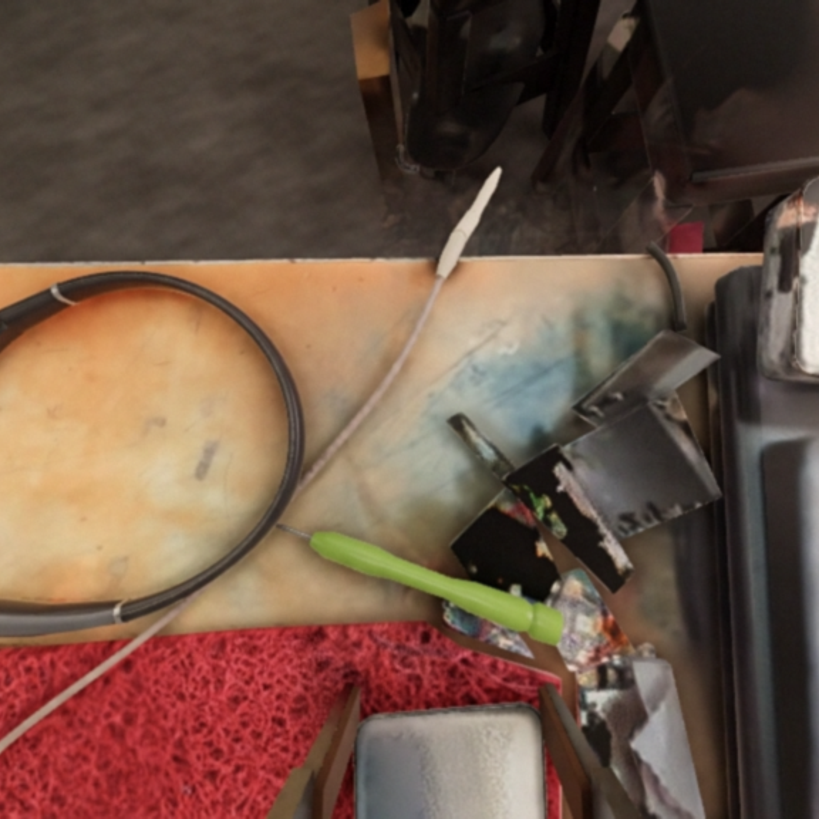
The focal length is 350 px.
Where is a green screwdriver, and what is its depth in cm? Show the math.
Location: (330, 543)
Endpoints: (314, 534), (561, 630)
Span in pixels = sqrt((561 - 314)**2 + (630 - 534)**2) = 265 px
True span ~ 11.1 cm
Depth = focal length * true span / span in pixels = 350 * 11.1 / 265 = 14.7 cm
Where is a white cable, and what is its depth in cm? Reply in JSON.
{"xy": [171, 613], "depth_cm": 15.4}
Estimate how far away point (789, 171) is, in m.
0.496
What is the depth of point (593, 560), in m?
0.150
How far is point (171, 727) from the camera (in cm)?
14.9
